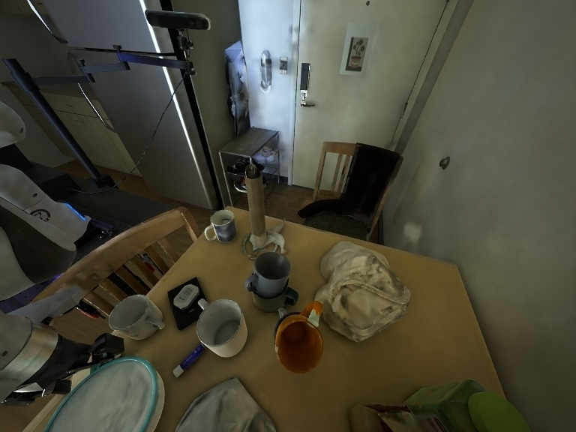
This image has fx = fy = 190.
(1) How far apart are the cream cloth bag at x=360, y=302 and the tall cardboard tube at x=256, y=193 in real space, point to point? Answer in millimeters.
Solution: about 372 mm
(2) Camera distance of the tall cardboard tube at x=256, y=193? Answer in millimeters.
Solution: about 492 mm
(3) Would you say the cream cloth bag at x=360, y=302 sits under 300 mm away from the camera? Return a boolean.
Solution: false
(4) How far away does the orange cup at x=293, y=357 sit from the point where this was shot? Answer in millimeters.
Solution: about 365 mm
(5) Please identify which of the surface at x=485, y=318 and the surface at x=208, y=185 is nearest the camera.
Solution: the surface at x=485, y=318
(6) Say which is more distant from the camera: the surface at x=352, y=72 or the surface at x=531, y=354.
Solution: the surface at x=352, y=72
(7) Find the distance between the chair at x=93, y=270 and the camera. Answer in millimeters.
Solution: about 490 mm
